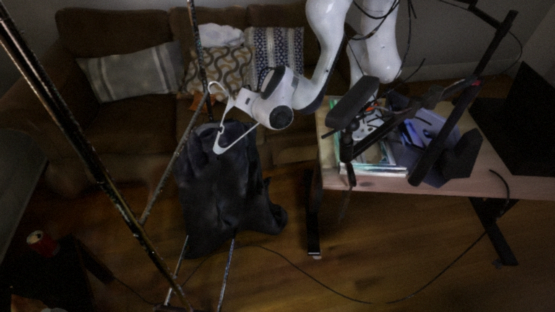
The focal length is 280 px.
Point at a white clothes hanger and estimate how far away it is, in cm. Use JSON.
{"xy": [221, 150], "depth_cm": 120.2}
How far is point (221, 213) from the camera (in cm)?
154.8
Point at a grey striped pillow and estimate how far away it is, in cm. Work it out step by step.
Location: (108, 71)
Edges: (89, 83), (184, 64)
Apparent size = sqrt((184 - 89)**2 + (83 - 64)**2) = 97 px
Physical size ~ 61.0 cm
Distance from the camera = focal length * physical size / apparent size = 280 * 61.0 / 97 = 176.1 cm
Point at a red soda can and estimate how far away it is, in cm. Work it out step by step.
Location: (50, 248)
Edges: (31, 233), (56, 254)
Apparent size = sqrt((56 - 31)**2 + (254 - 233)**2) = 33 px
Physical size ~ 12.7 cm
Distance from the camera = focal length * physical size / apparent size = 280 * 12.7 / 33 = 107.8 cm
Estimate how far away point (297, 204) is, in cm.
192.3
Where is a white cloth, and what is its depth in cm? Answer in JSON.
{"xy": [236, 37], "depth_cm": 188.2}
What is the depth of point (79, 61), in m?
1.824
